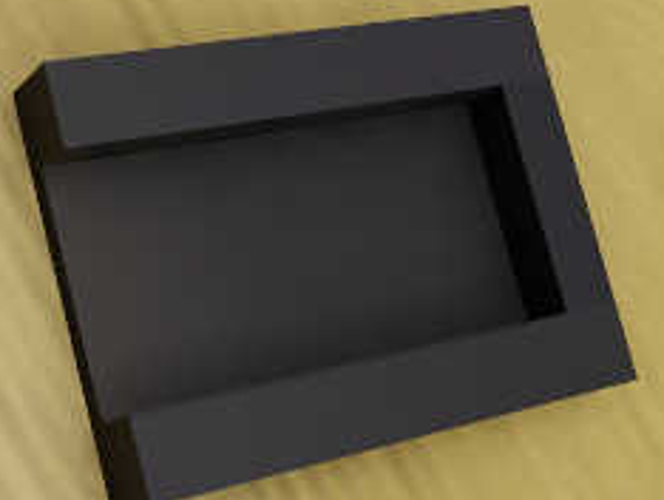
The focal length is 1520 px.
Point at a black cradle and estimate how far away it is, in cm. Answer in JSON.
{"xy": [421, 291], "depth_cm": 21.7}
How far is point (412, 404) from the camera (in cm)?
20.2
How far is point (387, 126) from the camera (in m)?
0.22
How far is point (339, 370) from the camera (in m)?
0.20
